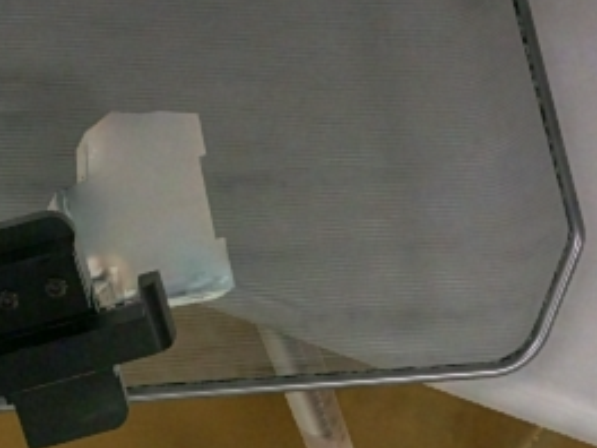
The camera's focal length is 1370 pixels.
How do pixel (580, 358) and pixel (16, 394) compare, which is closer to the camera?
pixel (16, 394)
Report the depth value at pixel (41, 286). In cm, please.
32.3 cm
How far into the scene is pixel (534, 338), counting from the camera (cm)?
50.9 cm
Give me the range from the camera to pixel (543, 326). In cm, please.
50.7 cm
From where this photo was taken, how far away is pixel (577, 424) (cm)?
56.1 cm
